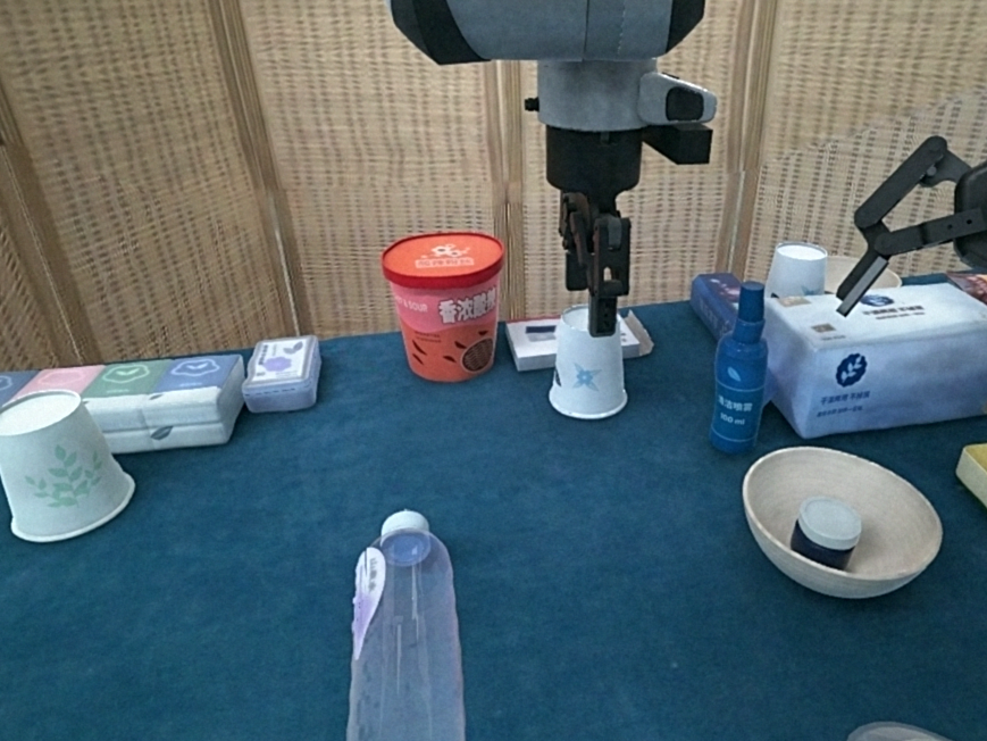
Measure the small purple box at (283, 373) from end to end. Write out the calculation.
Physical span: about 6.6 cm
Edge pixels: (246, 378), (319, 370)
Span in pixels = sqrt((319 - 246)^2 + (378 - 370)^2) = 73 px
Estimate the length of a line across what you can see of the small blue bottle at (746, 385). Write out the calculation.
Physical span: about 3.9 cm
Edge pixels: (715, 383), (765, 387)
Span in pixels = sqrt((765 - 715)^2 + (387 - 383)^2) = 50 px
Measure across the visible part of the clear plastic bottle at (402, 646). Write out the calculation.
Physical span: about 5.5 cm
Edge pixels: (353, 646), (459, 646)
Span in pixels = 459 - 353 = 106 px
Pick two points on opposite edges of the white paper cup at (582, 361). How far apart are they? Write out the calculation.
Physical span: about 6.1 cm
Edge pixels: (555, 361), (622, 361)
Span in pixels = 622 - 555 = 67 px
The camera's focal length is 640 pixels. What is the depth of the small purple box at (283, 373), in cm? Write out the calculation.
Distance from the camera = focal length * physical span / span in pixels = 640 * 6.6 / 73 = 57.9 cm
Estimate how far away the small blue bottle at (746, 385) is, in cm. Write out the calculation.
Distance from the camera = focal length * physical span / span in pixels = 640 * 3.9 / 50 = 49.9 cm
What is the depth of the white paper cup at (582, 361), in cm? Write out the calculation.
Distance from the camera = focal length * physical span / span in pixels = 640 * 6.1 / 67 = 58.3 cm
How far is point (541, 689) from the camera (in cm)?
35.8
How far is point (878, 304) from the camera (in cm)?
58.8
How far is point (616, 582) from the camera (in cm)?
42.3
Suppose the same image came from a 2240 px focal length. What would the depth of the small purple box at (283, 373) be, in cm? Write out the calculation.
Distance from the camera = focal length * physical span / span in pixels = 2240 * 6.6 / 73 = 202.5 cm
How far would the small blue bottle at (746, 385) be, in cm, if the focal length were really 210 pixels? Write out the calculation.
Distance from the camera = focal length * physical span / span in pixels = 210 * 3.9 / 50 = 16.4 cm
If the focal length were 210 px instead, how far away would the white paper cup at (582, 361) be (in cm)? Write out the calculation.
Distance from the camera = focal length * physical span / span in pixels = 210 * 6.1 / 67 = 19.1 cm
